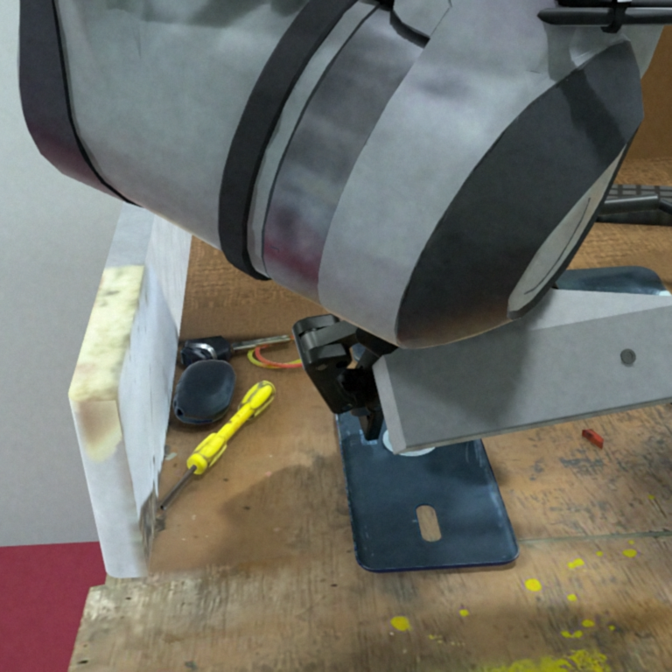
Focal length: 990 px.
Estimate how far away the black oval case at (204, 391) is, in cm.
61.4
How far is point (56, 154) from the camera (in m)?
0.316
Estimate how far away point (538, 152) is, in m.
0.250
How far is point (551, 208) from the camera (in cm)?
25.5
